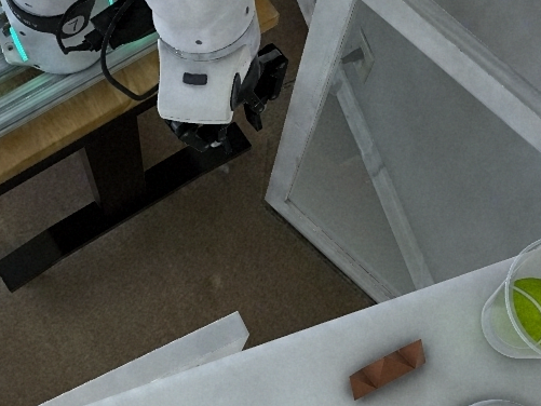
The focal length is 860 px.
Please report the distance between the lens and the spot at pixel (286,4). Use m. Just the number.
2.15
Tell me the distance from the camera to the spot at pixel (540,50). Use m. Just the number.
1.19
how far apart the spot at pixel (540,50) and the spot at pixel (286,4)
Use m. Just the number.
1.05
What's the z-distance of the spot at pixel (319,82) from the camera? Use m. Just the number.
1.27
